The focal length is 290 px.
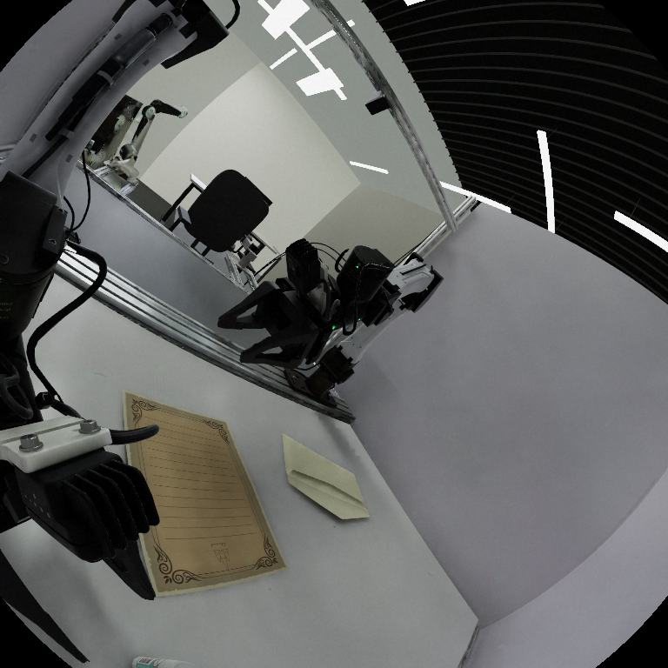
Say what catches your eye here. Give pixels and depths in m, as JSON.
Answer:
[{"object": "cream envelope", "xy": [304, 475], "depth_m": 0.483}]

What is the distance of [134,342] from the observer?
37.7 cm

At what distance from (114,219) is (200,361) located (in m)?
0.481

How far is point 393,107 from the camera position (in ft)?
2.008

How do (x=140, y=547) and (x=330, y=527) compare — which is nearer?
(x=140, y=547)

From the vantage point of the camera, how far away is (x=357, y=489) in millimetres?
573

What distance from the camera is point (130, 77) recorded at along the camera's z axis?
0.357ft

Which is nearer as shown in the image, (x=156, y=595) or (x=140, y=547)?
(x=156, y=595)

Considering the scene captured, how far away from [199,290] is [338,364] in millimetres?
431

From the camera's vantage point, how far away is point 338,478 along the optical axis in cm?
55.2

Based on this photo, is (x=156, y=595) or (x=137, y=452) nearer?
(x=156, y=595)

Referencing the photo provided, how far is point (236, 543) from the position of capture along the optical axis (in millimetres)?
257

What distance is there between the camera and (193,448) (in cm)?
32.6

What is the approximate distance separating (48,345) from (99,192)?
0.649 m

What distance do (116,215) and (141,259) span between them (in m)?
0.205

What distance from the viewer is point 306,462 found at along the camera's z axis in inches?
20.24

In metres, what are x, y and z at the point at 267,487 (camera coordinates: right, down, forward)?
(-0.098, 0.227, 0.384)

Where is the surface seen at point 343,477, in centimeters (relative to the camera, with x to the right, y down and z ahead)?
(1.9, 30.5, 57.2)
